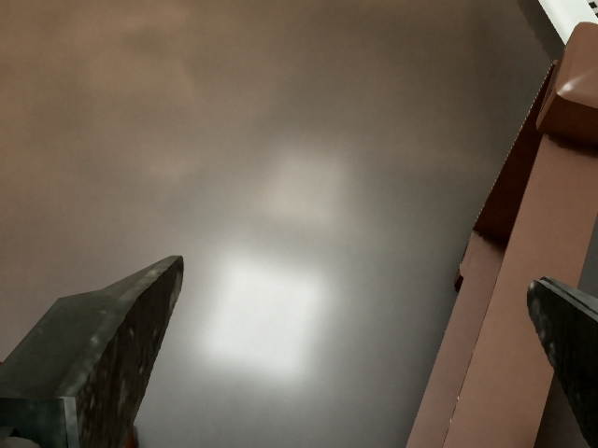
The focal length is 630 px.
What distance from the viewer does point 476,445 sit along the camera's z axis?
184mm

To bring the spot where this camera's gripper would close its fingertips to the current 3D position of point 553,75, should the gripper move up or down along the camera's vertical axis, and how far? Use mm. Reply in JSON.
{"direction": "up", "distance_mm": 64}

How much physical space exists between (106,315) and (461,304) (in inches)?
11.81

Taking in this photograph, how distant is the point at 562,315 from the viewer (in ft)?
0.38

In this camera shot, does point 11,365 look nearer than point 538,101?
Yes

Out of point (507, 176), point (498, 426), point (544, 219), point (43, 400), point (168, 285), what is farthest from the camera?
point (507, 176)

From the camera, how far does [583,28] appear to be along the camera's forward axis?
0.694ft

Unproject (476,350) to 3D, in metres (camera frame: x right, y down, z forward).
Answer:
(0.055, 0.039, 0.195)

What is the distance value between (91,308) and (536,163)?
0.17m

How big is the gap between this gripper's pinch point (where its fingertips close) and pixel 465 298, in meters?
0.25

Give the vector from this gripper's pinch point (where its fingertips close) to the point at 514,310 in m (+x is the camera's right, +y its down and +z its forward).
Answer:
(0.056, 0.017, 0.062)

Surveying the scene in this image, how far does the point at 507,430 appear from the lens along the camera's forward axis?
0.608ft

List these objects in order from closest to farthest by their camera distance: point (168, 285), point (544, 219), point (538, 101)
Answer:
point (168, 285)
point (544, 219)
point (538, 101)

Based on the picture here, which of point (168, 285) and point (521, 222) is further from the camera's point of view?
point (521, 222)

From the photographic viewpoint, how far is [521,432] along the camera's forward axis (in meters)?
0.18

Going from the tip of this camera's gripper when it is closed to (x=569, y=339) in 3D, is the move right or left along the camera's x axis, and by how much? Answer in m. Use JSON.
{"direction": "right", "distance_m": 0.036}

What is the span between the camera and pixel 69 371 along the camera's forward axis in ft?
0.26

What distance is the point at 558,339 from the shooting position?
116 millimetres

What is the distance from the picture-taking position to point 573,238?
20.8cm

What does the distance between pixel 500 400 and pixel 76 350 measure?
14.3cm

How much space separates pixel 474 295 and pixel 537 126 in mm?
163

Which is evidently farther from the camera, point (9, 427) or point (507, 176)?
point (507, 176)

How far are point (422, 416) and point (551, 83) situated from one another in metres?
0.20

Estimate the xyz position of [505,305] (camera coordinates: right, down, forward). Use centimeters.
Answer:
(6.6, 2.6, 20.0)

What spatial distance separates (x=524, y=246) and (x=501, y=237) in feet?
0.58

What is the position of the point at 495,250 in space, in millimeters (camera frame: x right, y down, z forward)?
(119, 16, 378)

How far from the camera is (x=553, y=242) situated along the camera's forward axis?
20.8cm
